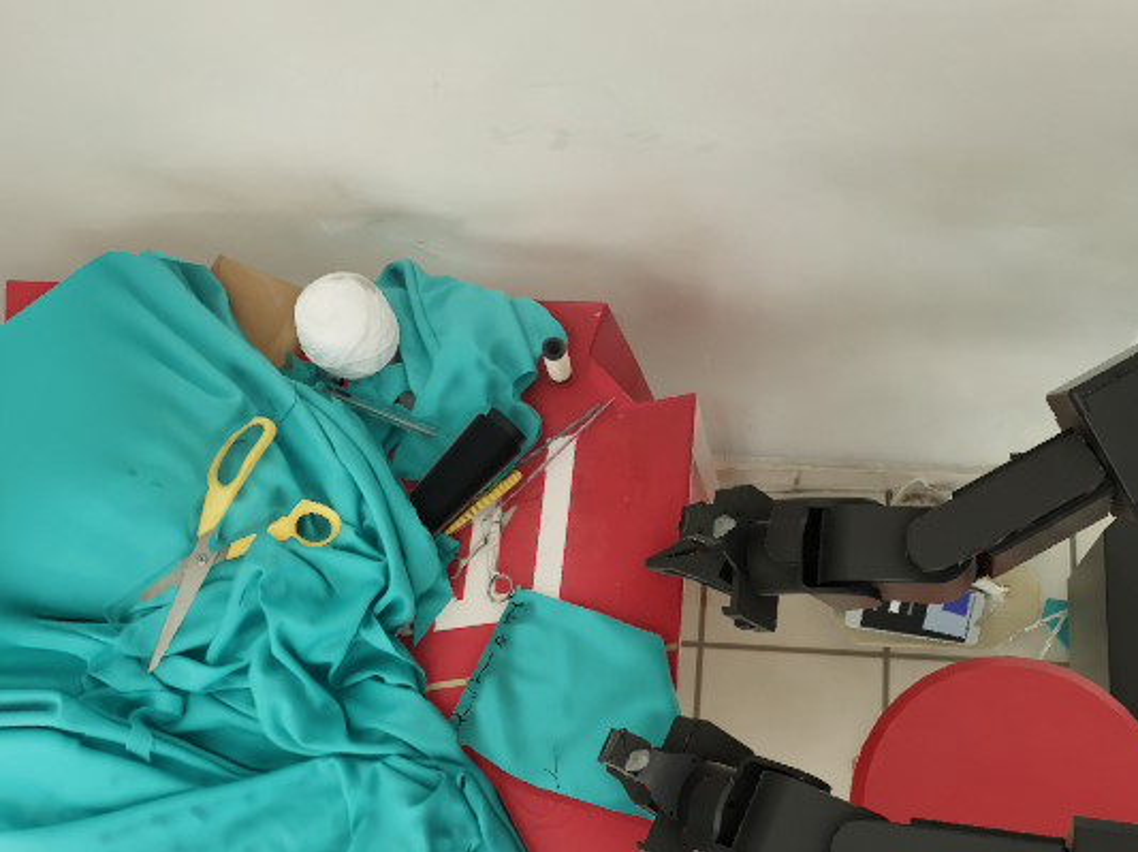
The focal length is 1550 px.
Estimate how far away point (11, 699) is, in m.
1.131
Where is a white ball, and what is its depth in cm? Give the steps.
Location: (359, 325)
Endpoints: (321, 277), (370, 375)
Size in the image = sqrt((370 - 321)**2 + (375 - 277)**2) = 110 px
Real size ~ 9.1 cm
Depth = focal length * real size / size in the image = 1550 * 9.1 / 110 = 128.2 cm
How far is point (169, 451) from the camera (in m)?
1.190
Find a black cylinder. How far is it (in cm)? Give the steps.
Location: (483, 445)
Endpoints: (416, 516), (512, 420)
Size in the image = sqrt((512 - 416)**2 + (516 - 420)**2) = 136 px
Real size ~ 10.8 cm
Depth = focal length * real size / size in the image = 1550 * 10.8 / 136 = 123.1 cm
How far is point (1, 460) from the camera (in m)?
1.268
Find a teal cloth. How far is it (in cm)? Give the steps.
Location: (438, 594)
Endpoints: (428, 627), (450, 536)
Size in the image = sqrt((450 - 428)**2 + (627 - 536)**2) = 94 px
Real size ~ 7.6 cm
Depth = focal length * real size / size in the image = 1550 * 7.6 / 94 = 125.3 cm
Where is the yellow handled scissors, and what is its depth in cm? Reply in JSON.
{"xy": [201, 560], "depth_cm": 118.0}
